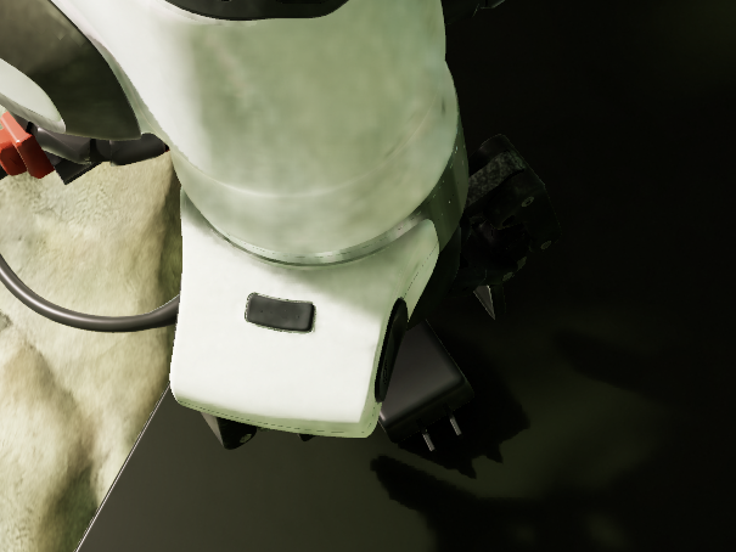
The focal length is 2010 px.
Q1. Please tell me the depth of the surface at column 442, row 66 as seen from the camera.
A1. 55.8 cm.

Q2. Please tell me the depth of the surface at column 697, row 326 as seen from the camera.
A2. 82.2 cm.

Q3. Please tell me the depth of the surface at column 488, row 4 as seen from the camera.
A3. 67.4 cm.

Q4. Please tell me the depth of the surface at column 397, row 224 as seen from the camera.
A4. 59.3 cm.

